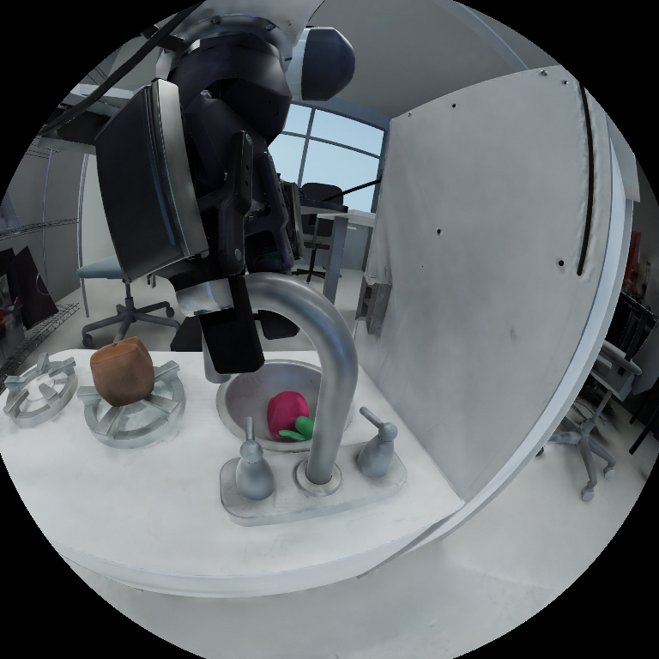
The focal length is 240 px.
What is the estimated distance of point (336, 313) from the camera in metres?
0.114

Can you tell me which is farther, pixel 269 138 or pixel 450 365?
pixel 450 365

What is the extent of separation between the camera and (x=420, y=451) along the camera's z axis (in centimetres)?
22.2

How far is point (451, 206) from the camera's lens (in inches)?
7.41

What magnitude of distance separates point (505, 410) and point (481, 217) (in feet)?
0.508

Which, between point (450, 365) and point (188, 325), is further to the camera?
point (188, 325)

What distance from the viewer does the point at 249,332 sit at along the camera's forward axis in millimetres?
86

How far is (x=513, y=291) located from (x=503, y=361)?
5.3cm

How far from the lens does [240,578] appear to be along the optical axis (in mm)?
122

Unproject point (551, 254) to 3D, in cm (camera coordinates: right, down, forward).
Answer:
(14.6, -4.9, 10.6)

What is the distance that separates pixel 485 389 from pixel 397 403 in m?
0.130

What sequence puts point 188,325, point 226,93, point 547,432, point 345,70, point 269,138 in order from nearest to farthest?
point 226,93 < point 269,138 < point 345,70 < point 547,432 < point 188,325

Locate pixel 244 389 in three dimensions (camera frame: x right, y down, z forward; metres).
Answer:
(-0.115, 0.082, 0.308)

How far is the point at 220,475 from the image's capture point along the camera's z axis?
0.496 ft

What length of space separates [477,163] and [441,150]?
0.182 ft

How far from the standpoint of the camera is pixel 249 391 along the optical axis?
0.314 meters

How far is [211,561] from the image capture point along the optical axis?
9.5 centimetres
